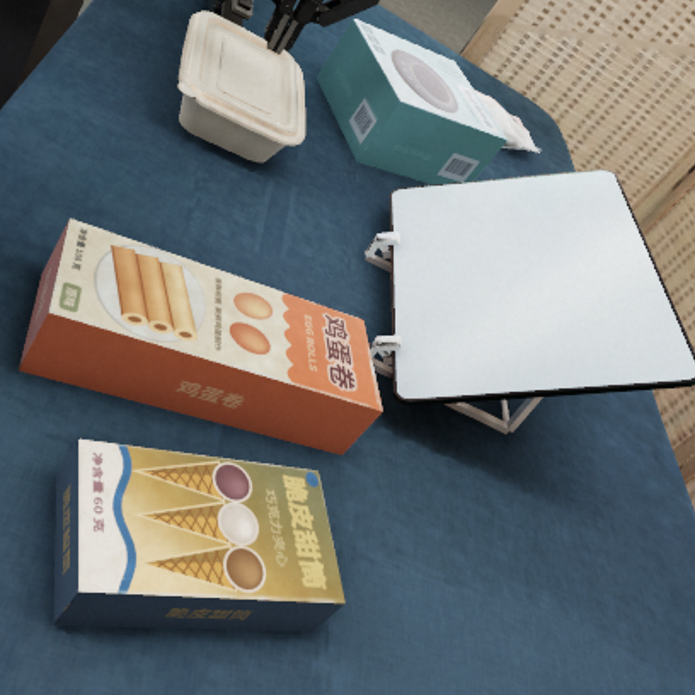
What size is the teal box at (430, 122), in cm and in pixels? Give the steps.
True size ≈ 23.4 cm
Edges: (318, 74), (498, 151)
Size in the image = √((498 - 318)² + (151 - 74)²) = 196 px
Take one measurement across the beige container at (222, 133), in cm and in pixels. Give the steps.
True size ≈ 9.3 cm
Edges: (180, 109), (271, 156)
Size in the image = √((271 - 180)² + (156 - 109)²) = 102 px
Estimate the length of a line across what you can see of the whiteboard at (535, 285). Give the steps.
True size ≈ 22.2 cm
Edges: (391, 295), (660, 277)
Size in the image = √((660 - 391)² + (295 - 277)²) = 270 px
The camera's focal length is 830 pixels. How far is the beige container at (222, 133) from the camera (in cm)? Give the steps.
Distance = focal length × true size / size in the image = 830 × 9.3 / 102 = 75.7 cm
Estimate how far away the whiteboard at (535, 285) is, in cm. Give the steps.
Distance = focal length × true size / size in the image = 830 × 22.2 / 270 = 68.2 cm
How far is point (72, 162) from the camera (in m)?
0.65
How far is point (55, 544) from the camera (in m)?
0.42
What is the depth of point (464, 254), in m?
0.74
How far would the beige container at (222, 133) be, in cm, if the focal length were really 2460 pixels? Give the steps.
Distance = focal length × true size / size in the image = 2460 × 9.3 / 102 = 224.3 cm
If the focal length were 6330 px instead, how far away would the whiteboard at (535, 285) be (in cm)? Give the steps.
Distance = focal length × true size / size in the image = 6330 × 22.2 / 270 = 520.5 cm
